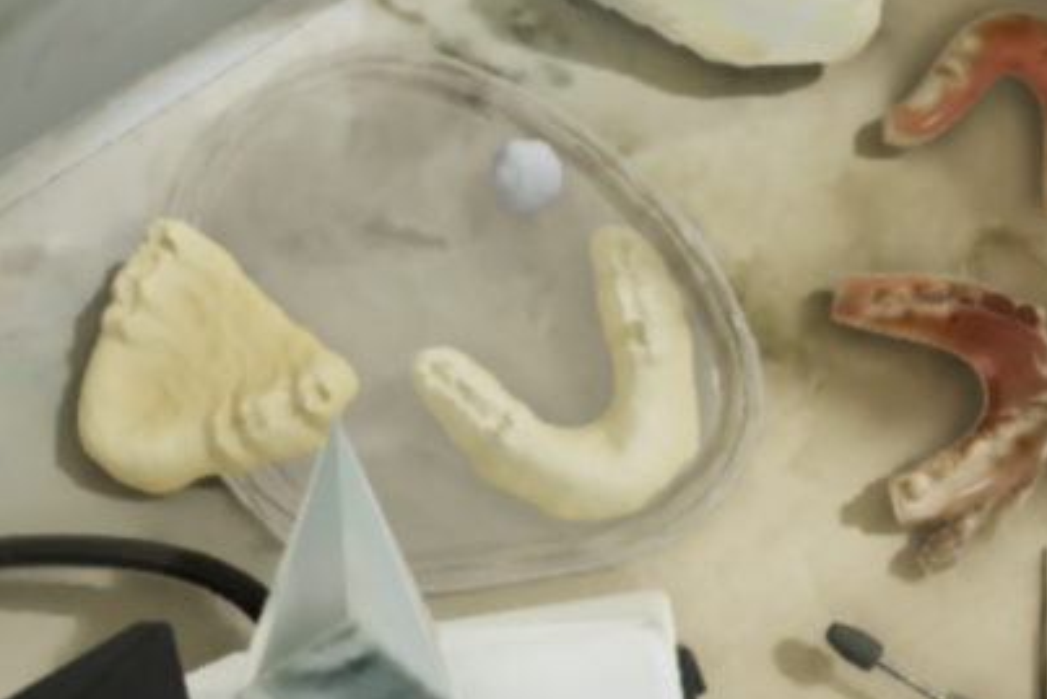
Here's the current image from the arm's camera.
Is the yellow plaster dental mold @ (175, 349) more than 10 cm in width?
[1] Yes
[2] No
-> [2]
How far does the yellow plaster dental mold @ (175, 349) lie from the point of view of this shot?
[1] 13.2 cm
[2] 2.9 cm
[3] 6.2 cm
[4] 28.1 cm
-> [4]
